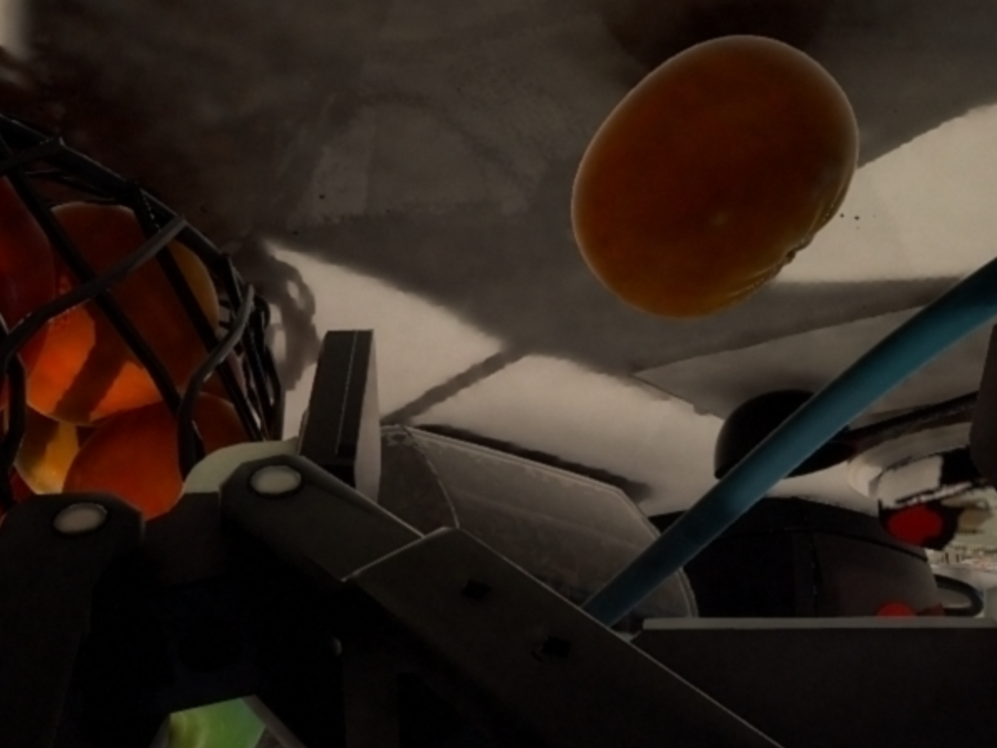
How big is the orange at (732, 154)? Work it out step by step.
True span: about 5.2 cm
Edges: (603, 285), (821, 66)
Span in pixels = sqrt((821 - 603)^2 + (285 - 66)^2) = 309 px
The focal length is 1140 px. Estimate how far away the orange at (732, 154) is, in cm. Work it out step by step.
Depth = focal length * true span / span in pixels = 1140 * 5.2 / 309 = 19.2 cm
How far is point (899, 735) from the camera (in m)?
0.08
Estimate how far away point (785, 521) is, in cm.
51.7
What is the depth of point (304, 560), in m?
0.10
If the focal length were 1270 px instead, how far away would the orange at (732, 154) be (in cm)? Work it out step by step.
Depth = focal length * true span / span in pixels = 1270 * 5.2 / 309 = 21.4 cm
